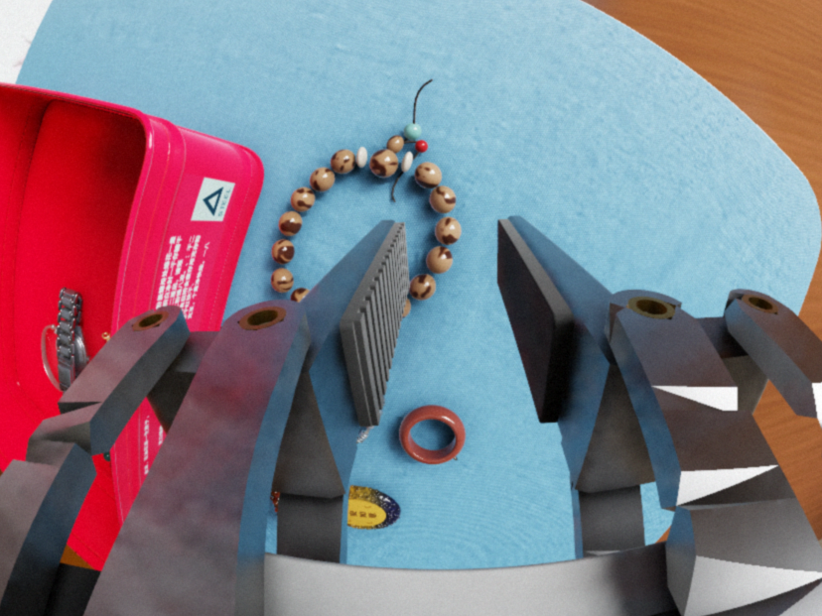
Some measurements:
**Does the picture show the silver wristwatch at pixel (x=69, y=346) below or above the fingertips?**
In the picture, the silver wristwatch at pixel (x=69, y=346) is below the fingertips.

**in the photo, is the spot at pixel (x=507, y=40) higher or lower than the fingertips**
The spot at pixel (x=507, y=40) is higher in the photo.

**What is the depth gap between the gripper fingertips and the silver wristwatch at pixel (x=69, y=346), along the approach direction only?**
1.7 cm forward.

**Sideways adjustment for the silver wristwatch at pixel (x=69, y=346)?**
23.1 cm to the left, more or less.

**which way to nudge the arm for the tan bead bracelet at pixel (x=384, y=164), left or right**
Left for the tan bead bracelet at pixel (x=384, y=164).

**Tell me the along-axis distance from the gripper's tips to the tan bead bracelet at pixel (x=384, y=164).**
3.5 cm.

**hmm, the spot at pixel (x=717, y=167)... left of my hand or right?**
From what I can see, right.

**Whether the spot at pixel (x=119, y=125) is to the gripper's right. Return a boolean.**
False

